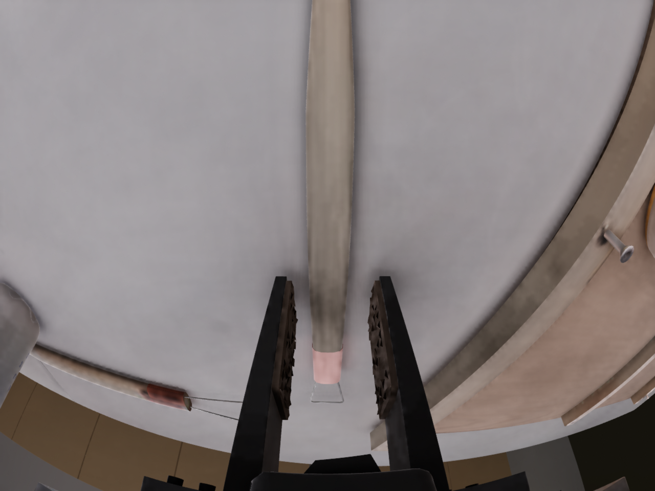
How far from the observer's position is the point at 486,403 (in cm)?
19.9

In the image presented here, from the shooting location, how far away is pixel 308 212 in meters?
0.095

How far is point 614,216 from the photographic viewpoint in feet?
0.258

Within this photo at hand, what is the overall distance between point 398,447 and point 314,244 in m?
0.068

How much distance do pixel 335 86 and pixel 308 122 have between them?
13mm

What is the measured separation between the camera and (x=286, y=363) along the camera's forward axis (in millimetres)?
90

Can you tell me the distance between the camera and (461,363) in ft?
0.479

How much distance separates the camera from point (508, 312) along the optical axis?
0.123 m

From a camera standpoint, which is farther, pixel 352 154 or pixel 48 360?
pixel 48 360

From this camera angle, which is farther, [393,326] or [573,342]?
[573,342]

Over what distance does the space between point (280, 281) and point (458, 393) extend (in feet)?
0.400

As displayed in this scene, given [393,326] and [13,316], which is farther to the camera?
[13,316]

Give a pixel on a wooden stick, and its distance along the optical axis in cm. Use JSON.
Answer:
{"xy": [332, 268], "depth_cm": 10.7}

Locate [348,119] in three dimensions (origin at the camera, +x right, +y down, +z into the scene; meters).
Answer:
(0.006, -0.034, 0.077)

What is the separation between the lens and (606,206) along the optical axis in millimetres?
79

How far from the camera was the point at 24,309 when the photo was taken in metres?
0.138

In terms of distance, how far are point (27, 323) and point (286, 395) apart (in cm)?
21.2

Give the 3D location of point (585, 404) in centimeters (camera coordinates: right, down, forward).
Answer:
(31.0, 19.1, 23.8)
